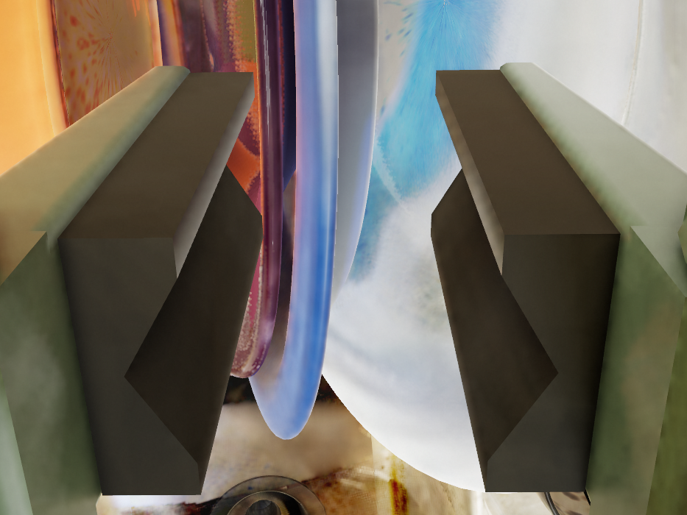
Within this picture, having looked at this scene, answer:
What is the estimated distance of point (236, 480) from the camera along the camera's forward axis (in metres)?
0.645

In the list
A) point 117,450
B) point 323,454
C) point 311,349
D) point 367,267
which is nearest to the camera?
point 117,450

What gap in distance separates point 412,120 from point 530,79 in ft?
0.514

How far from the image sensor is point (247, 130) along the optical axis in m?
0.247

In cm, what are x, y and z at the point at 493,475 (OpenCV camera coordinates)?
(1.1, 1.6, 6.3)

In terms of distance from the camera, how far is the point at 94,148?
69mm

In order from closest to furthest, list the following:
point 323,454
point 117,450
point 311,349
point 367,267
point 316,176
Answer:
point 117,450 → point 316,176 → point 311,349 → point 367,267 → point 323,454

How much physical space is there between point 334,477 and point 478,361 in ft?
2.002

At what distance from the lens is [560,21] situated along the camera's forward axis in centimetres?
18.2

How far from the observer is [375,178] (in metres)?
0.272

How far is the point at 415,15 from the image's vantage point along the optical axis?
0.768 ft

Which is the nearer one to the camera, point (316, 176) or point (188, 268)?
point (188, 268)

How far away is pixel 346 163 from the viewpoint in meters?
0.153

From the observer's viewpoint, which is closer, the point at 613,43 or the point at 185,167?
the point at 185,167

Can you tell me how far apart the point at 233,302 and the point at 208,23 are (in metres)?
0.206

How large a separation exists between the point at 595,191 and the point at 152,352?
0.035 m

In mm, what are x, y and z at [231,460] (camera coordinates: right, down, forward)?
(-86, 156, 642)

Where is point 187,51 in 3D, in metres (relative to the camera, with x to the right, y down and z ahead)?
(-0.052, -0.069, 0.282)

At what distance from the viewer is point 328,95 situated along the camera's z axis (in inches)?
4.84

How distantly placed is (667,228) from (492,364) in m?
0.022

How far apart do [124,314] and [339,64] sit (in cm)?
9.3

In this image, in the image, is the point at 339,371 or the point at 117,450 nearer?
the point at 117,450

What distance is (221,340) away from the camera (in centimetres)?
7.7
